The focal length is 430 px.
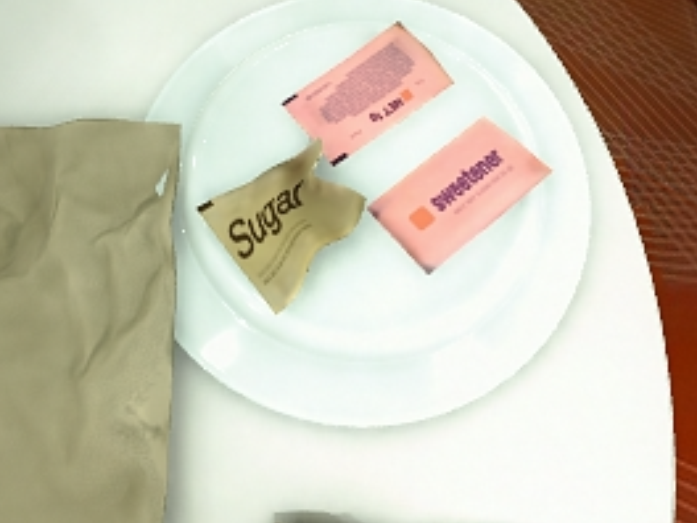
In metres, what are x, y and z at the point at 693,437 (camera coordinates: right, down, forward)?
(0.338, 0.170, 0.400)

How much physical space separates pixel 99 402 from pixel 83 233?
0.201 ft

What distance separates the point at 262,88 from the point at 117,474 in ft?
0.484

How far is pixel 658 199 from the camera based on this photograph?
46.1 cm

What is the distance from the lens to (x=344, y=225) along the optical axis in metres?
0.146

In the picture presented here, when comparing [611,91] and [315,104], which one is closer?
[315,104]

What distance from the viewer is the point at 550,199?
0.562 ft

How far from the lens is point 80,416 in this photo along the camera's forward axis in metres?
0.149

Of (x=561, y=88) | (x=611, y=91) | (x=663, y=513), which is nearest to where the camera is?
(x=663, y=513)

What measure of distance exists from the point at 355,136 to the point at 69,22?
142mm

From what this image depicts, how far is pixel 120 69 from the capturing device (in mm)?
194

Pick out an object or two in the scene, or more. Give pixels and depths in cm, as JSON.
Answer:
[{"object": "pink packet", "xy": [399, 69], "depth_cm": 17.2}, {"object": "brown napkin", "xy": [64, 363], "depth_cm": 15.7}, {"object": "white plate", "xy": [365, 320], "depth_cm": 15.2}, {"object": "brown sugar packet", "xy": [260, 236], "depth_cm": 15.4}]

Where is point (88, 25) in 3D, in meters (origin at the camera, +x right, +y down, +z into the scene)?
(-0.114, -0.106, 0.199)

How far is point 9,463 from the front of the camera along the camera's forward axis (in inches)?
6.03

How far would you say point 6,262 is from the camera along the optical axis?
0.563ft

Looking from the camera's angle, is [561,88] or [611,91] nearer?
[561,88]

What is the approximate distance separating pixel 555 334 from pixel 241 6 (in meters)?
0.199

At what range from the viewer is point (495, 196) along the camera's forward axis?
6.30 inches
